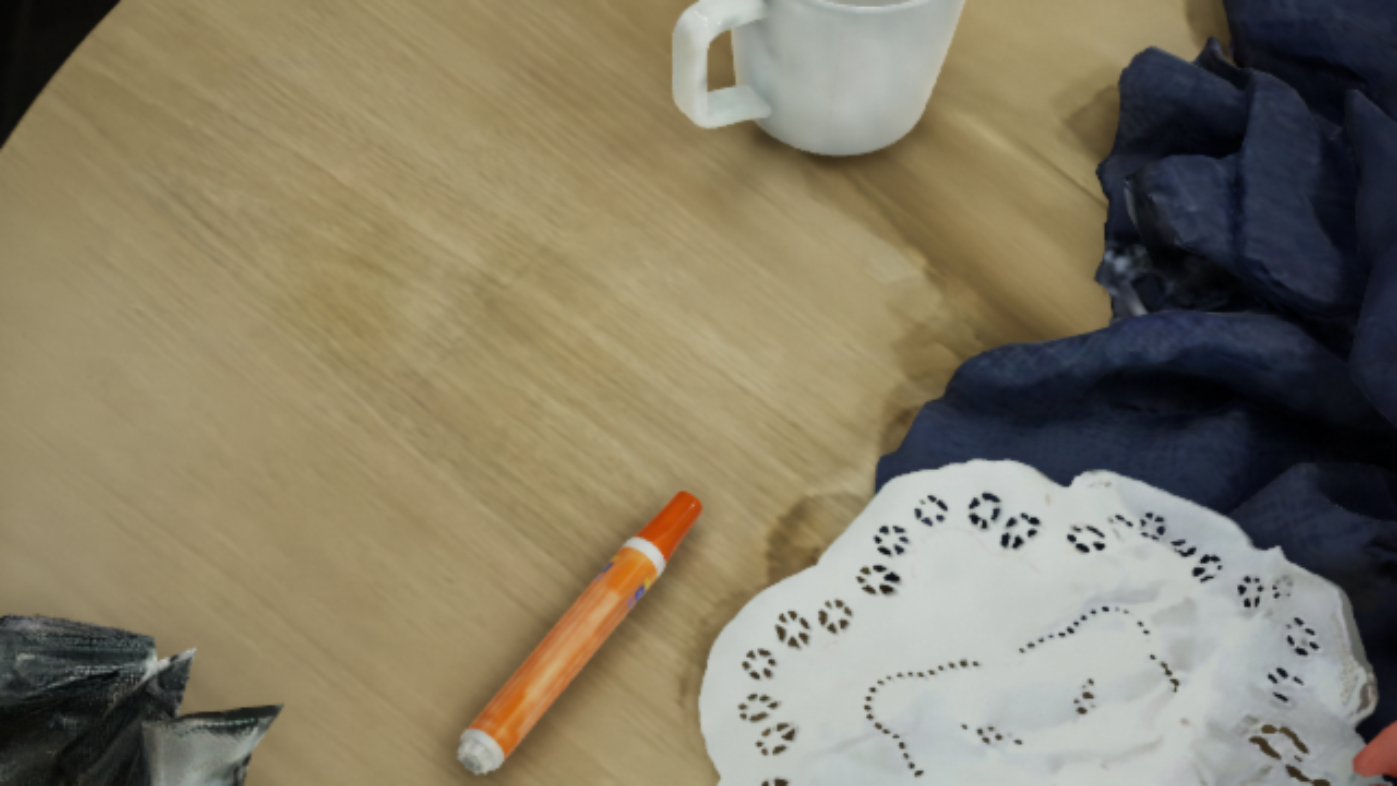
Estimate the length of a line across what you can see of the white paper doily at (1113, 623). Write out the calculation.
Real span ~ 20.7 cm
Opposite edges: (729, 623), (1355, 623)
Span in the image = 1355 - 729 = 626 px
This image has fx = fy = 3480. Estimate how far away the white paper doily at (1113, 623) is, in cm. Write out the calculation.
Distance = focal length * real span / span in the image = 3480 * 20.7 / 626 = 115.1 cm
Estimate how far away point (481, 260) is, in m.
1.278
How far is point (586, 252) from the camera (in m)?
1.284
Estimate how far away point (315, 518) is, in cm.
119.7
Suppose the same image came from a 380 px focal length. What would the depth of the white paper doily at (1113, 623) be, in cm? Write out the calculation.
Distance = focal length * real span / span in the image = 380 * 20.7 / 626 = 12.6 cm
